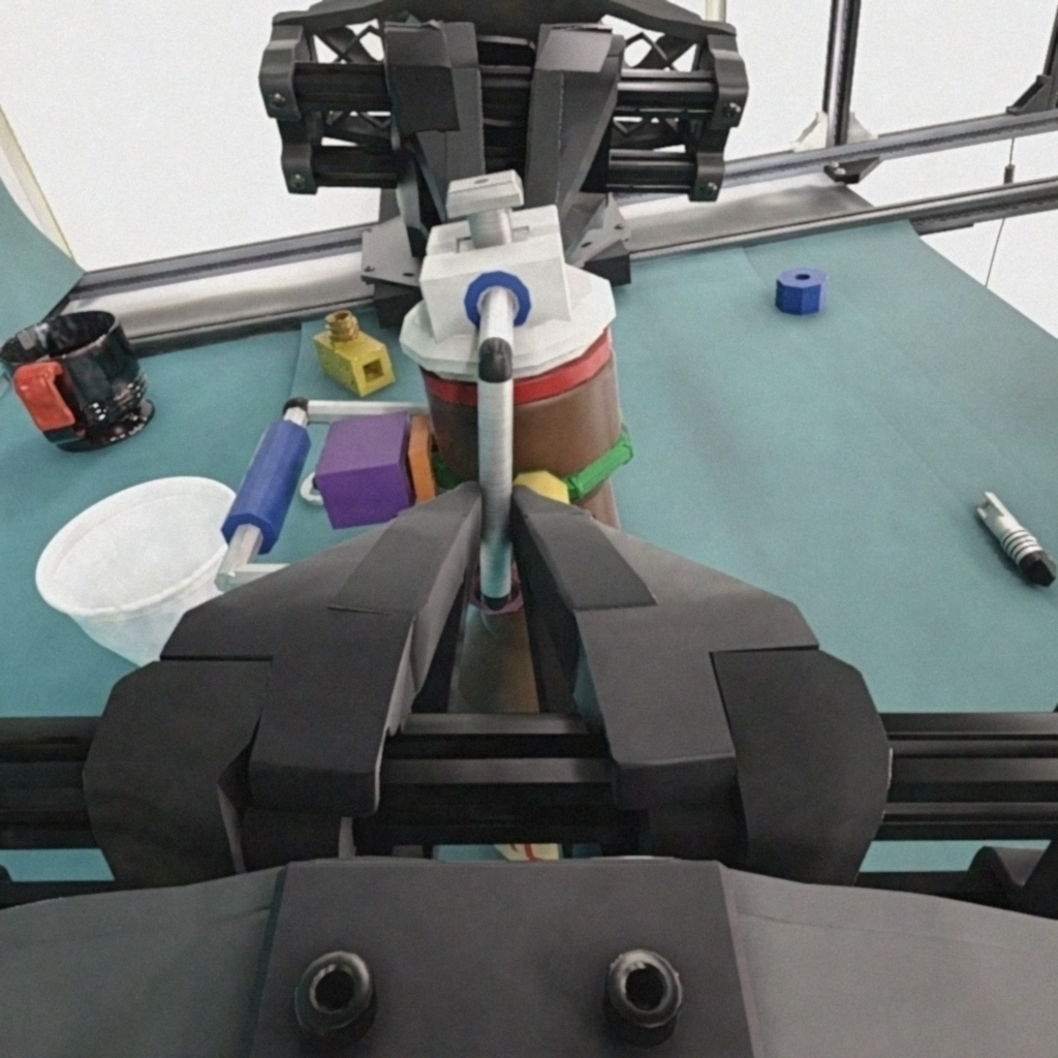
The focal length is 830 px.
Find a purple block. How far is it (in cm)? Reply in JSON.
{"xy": [358, 487], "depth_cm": 19.3}
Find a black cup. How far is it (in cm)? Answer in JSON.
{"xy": [84, 409], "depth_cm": 51.7}
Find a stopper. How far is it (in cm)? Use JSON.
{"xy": [440, 329], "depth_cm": 16.6}
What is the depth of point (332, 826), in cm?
7.6
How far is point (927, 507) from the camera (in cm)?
38.8
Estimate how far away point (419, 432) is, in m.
0.200
